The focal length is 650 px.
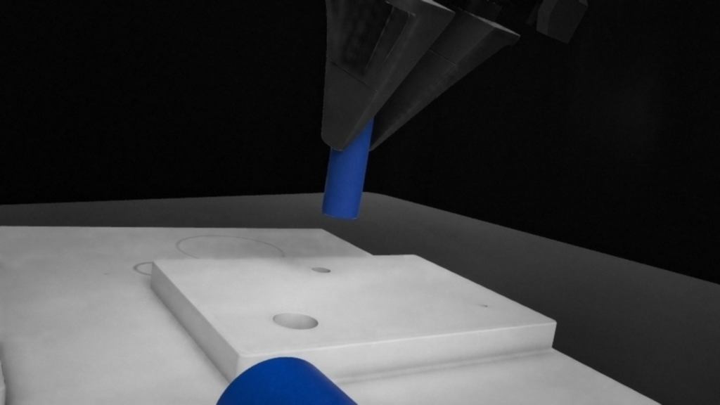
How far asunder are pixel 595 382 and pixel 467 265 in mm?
193

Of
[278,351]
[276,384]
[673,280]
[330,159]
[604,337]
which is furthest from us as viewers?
[673,280]

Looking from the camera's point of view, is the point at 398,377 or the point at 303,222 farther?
the point at 303,222

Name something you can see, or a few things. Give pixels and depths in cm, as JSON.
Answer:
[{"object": "blue cylinder", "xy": [338, 173], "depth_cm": 26.9}]

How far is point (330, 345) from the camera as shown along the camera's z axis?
223mm

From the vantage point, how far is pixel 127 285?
292 millimetres

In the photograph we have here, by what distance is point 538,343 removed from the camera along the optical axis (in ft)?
0.925

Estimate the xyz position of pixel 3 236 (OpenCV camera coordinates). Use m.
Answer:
(-0.186, 0.018, 0.338)

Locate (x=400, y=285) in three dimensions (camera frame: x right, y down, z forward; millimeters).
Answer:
(19, 39, 306)

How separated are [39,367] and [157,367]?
0.036m

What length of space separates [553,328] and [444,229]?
0.283 meters

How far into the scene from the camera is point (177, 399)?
0.199 m

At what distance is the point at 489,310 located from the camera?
288mm

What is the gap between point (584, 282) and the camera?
1.478 feet

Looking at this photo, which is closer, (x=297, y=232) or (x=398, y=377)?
(x=398, y=377)

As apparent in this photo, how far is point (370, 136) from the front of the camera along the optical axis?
0.273 metres

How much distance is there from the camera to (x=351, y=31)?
0.244 m

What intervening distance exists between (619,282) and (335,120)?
0.298m
